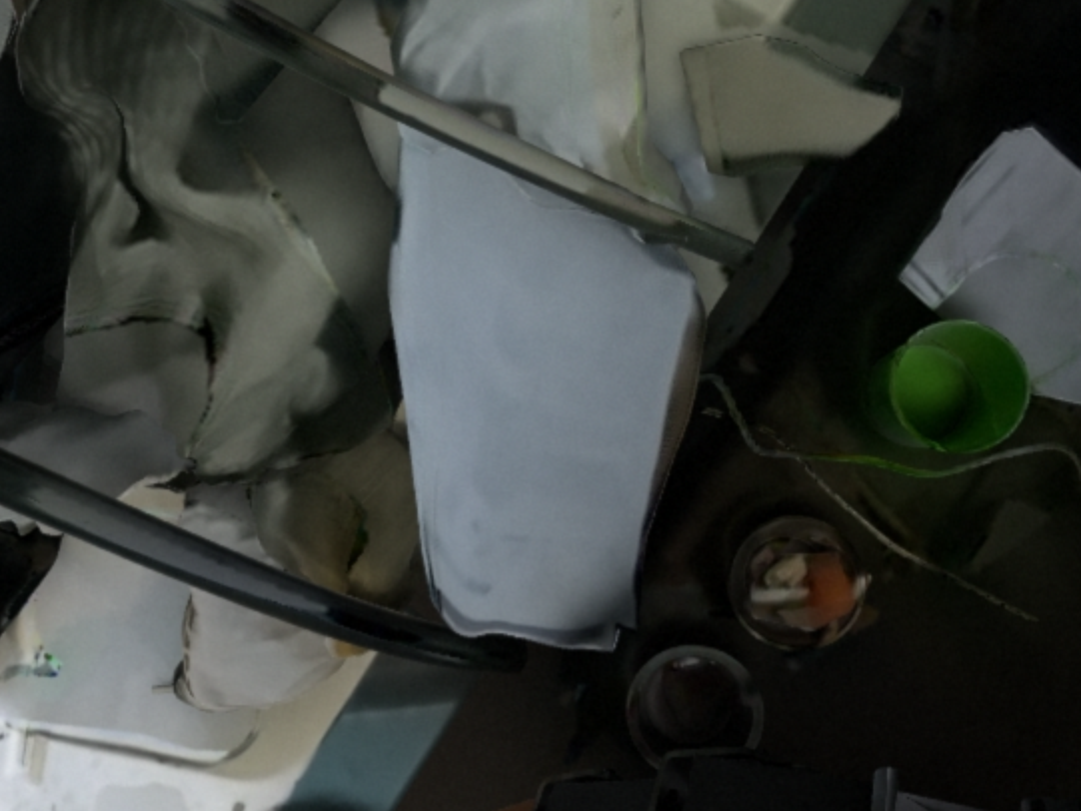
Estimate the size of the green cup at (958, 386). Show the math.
Actual size ~ 10.6 cm
Endpoints: (869, 372), (1028, 397)
Apparent size = sqrt((1028 - 869)**2 + (397 - 372)**2) = 161 px
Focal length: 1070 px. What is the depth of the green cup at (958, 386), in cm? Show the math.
Depth = focal length * actual size / apparent size = 1070 * 10.6 / 161 = 70.4 cm
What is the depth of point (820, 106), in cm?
38.8
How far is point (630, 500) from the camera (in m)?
0.38
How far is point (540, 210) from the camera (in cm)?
37.5
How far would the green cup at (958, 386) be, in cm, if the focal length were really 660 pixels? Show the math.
Depth = focal length * actual size / apparent size = 660 * 10.6 / 161 = 43.5 cm
